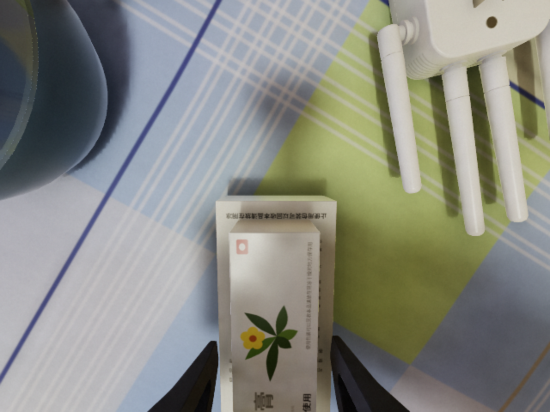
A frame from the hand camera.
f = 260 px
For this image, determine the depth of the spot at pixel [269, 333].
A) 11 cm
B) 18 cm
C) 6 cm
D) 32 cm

A

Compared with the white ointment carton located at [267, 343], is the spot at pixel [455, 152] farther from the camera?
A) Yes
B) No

A

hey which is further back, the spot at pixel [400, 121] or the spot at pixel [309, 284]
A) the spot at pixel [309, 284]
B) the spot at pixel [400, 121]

B

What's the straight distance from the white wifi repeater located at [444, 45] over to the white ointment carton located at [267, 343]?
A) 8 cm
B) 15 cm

B

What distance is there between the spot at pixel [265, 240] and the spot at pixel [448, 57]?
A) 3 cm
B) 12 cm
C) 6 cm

B

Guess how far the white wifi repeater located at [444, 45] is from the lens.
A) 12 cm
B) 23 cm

A

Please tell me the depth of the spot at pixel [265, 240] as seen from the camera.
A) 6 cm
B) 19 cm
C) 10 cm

C

